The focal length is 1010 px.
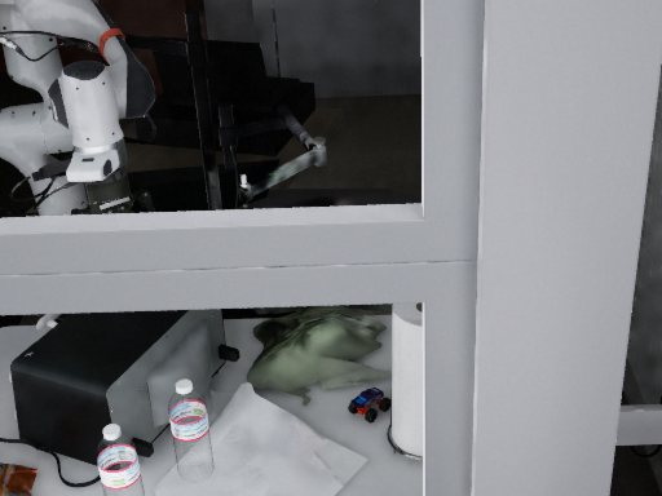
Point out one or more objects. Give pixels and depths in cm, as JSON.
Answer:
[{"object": "water bottle", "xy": [198, 459], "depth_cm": 171.3}, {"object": "toy truck", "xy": [373, 394], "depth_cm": 186.0}, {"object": "green cloth", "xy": [334, 341], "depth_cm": 200.0}]

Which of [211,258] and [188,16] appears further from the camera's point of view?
[188,16]

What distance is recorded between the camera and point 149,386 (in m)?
1.763

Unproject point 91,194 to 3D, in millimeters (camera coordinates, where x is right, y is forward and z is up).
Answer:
(-415, 1758, 93)

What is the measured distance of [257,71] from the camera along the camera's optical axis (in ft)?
9.336

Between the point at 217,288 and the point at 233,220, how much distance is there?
0.071m

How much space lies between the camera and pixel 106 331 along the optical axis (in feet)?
5.891

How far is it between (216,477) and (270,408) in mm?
167

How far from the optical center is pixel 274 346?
2.041m

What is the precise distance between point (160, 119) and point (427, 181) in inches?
84.20

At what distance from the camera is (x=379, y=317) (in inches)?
85.01

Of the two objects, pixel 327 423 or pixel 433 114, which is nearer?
pixel 433 114

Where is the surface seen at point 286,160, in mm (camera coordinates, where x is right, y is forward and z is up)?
(-126, 2861, 246)

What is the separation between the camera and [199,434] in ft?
5.548

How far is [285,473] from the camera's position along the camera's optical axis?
5.701 feet

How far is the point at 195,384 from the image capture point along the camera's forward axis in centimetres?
184.0

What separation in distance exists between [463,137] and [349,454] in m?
1.011

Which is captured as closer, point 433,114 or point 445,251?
point 433,114
